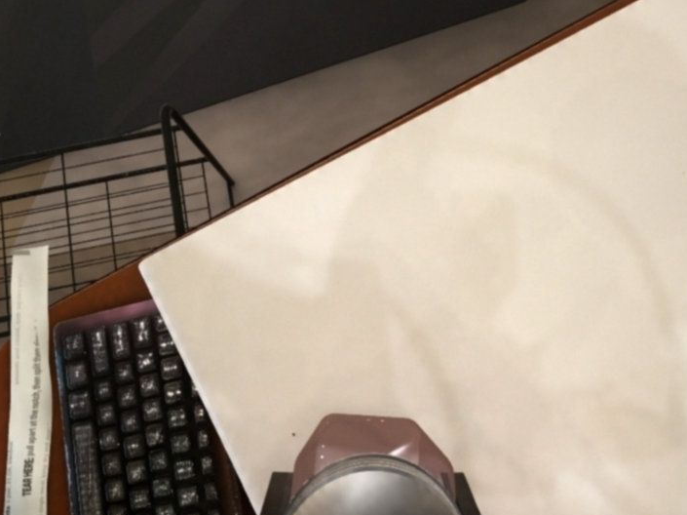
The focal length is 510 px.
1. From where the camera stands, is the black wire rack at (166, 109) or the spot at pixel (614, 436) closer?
spot at pixel (614, 436)
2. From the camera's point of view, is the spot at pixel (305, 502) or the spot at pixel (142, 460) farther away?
spot at pixel (142, 460)
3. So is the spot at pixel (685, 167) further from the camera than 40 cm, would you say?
No
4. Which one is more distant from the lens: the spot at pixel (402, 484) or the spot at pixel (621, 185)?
spot at pixel (621, 185)
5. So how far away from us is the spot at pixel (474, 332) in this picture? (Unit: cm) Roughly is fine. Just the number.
22
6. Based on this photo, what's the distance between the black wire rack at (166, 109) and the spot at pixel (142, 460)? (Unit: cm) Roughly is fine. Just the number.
62
